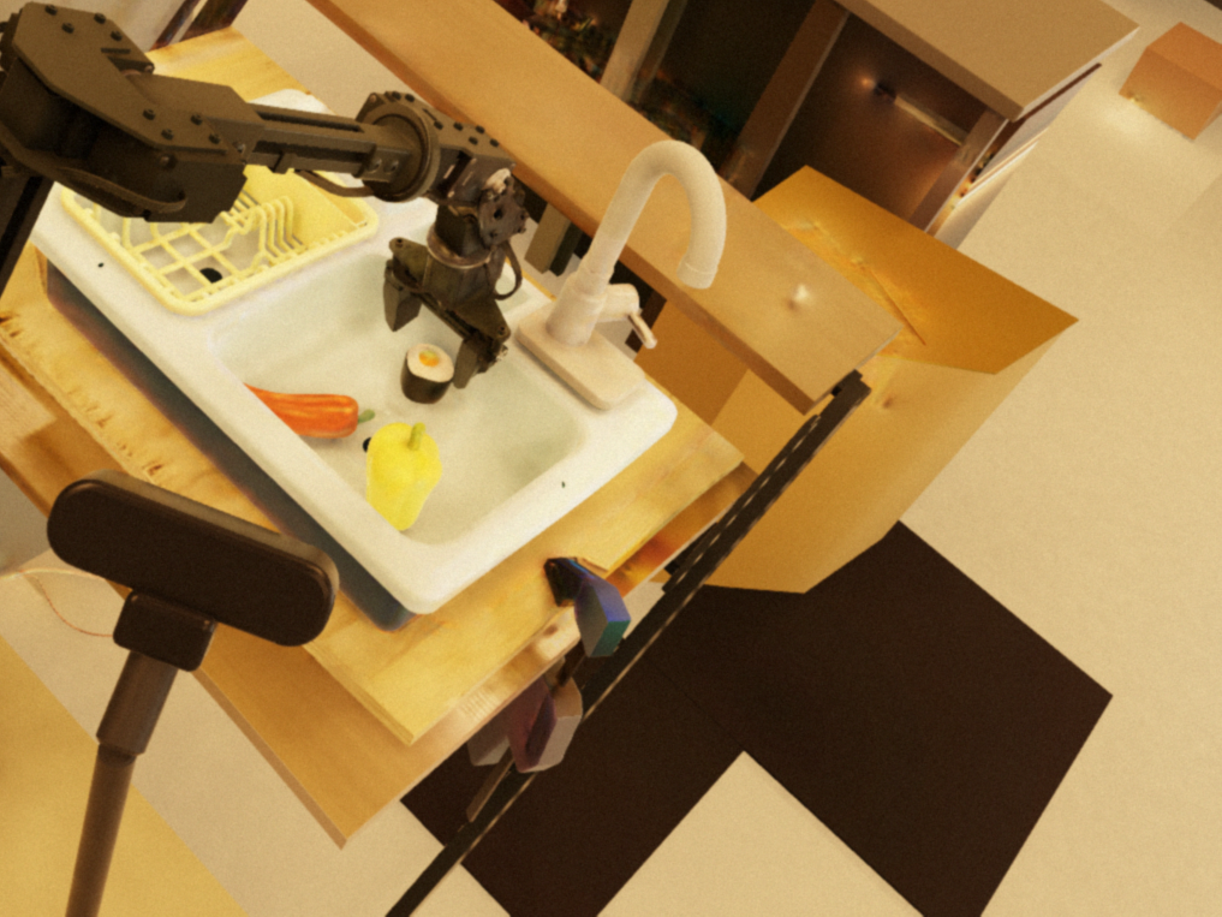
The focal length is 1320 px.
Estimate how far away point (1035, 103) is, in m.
1.676
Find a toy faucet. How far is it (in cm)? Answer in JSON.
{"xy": [559, 323], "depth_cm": 86.8}
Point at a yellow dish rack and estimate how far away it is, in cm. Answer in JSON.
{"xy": [302, 218], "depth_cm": 92.6}
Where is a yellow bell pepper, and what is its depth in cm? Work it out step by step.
Pixel: (404, 456)
Opposite edges: (404, 423), (404, 530)
Size in the image = 530 - 423 = 107 px
Actual size: about 6.9 cm
Depth = focal length * actual size / size in the image = 1320 * 6.9 / 107 = 85.1 cm
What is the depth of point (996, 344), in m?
1.648
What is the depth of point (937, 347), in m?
1.606
